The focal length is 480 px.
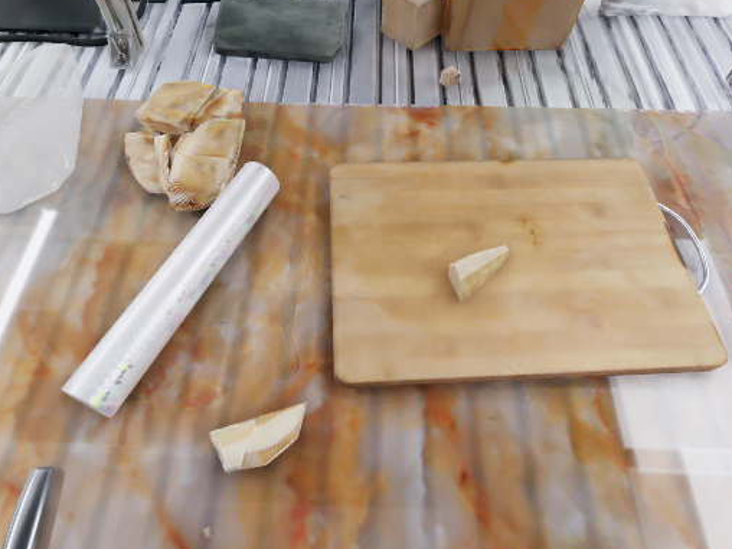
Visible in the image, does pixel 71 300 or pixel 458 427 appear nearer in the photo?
pixel 458 427

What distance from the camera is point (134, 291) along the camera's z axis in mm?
435

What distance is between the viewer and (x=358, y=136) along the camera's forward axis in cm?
55.4

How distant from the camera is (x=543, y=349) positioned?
404 mm

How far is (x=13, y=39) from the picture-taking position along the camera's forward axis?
24.29 inches

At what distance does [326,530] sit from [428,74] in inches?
20.92

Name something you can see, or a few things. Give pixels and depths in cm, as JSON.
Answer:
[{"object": "wooden cutting board", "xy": [579, 319], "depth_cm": 42.1}, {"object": "light brown block", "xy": [409, 5], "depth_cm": 60.1}, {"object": "shiny silver roll", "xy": [130, 352], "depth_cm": 36.4}]

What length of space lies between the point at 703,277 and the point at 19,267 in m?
0.64

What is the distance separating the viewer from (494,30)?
623mm

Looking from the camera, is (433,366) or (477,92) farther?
(477,92)

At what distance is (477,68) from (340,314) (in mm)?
404

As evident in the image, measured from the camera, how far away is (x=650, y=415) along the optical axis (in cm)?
39.3

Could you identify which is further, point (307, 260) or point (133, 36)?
point (133, 36)

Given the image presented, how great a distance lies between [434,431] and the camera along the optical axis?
0.38 metres

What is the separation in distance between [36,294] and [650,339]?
0.55 m

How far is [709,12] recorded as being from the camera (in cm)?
71.4

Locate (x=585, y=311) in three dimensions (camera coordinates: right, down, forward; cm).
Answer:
(19.3, 3.5, 42.5)

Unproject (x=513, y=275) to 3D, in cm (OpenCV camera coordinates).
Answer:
(13.4, 0.3, 44.2)
